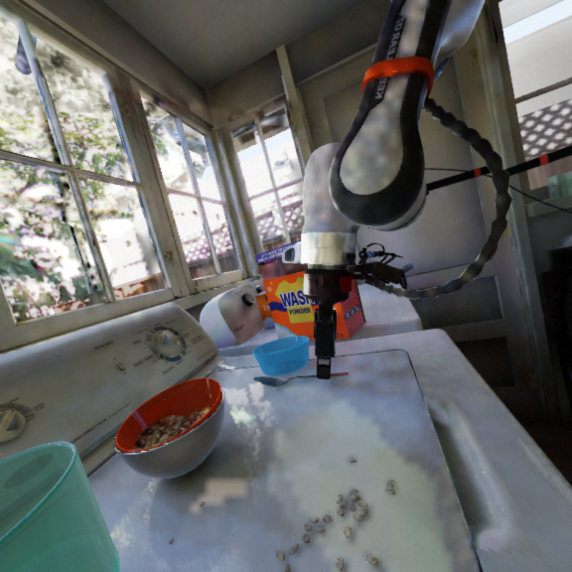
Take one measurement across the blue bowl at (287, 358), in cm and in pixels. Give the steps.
Physical size ≈ 10.2 cm
Edge pixels: (258, 362), (308, 350)
Size in the image = √((308 − 258)² + (362 − 350)²) = 51 px
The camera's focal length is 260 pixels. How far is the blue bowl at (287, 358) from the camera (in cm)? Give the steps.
Depth = focal length × physical size ÷ size in the image = 260 × 10.2 ÷ 51 = 52.0 cm
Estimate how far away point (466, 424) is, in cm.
27.5
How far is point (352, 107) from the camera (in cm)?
138.1
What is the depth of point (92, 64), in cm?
93.2
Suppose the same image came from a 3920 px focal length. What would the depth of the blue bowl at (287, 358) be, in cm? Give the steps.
Depth = focal length × physical size ÷ size in the image = 3920 × 10.2 ÷ 51 = 784.0 cm
